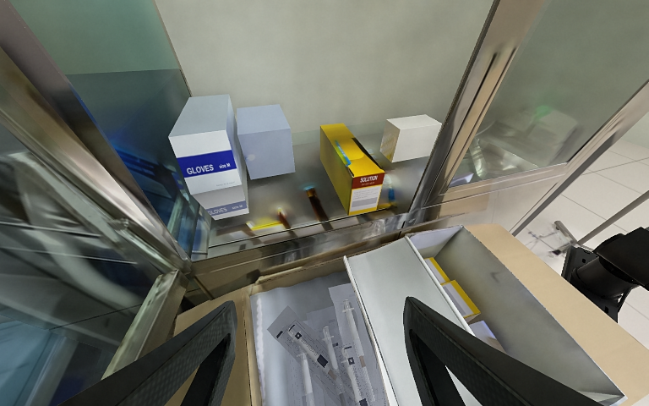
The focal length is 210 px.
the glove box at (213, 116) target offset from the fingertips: 7.2 inches left, 4.2 inches up and 12.9 inches forward
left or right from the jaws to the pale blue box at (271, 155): left
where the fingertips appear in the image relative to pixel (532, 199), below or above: below
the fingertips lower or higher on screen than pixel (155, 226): lower
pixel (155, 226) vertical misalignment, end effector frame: 0.8 inches down
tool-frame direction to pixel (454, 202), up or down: down
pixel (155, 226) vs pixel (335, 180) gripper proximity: pixel (155, 226)
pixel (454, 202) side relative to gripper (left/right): right
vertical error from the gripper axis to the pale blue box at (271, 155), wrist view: 1.4 inches up
